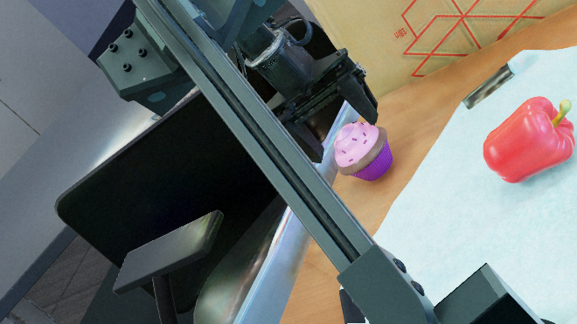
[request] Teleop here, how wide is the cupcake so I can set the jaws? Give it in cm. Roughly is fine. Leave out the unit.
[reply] 5
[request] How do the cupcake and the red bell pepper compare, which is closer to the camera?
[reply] red bell pepper
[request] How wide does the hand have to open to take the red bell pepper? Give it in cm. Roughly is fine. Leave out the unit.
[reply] 6
